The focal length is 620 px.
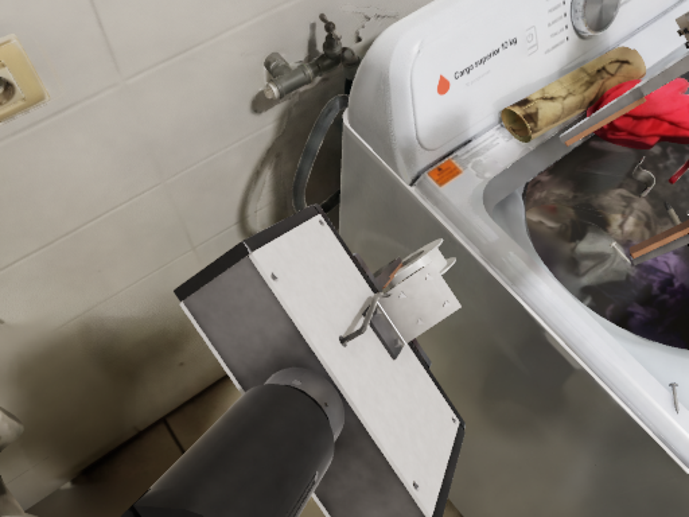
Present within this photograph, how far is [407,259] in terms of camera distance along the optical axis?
16.80 inches

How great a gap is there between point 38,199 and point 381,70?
1.525ft

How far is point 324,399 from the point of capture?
0.240m

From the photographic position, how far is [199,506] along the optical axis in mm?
168

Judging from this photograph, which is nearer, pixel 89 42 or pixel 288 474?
pixel 288 474

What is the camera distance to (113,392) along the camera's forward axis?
1.276 m

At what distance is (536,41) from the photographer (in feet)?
2.371

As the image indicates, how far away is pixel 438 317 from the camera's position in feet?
1.017

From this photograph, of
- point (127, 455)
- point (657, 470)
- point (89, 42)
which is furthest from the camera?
point (127, 455)

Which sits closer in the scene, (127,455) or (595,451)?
(595,451)

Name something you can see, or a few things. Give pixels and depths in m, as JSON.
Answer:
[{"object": "grey hose", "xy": [308, 152], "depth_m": 0.791}, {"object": "grey water tap", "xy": [294, 80], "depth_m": 0.832}]

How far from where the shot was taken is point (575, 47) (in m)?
0.764

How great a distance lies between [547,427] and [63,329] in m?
0.760

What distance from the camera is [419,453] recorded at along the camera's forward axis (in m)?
0.270

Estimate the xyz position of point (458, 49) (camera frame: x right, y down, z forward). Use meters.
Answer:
(0.122, -0.224, 0.663)

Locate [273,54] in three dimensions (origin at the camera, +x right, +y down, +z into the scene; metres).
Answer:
(-0.097, -0.280, 0.850)

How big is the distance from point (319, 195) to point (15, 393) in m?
0.644

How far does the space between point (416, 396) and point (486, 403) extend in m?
0.638
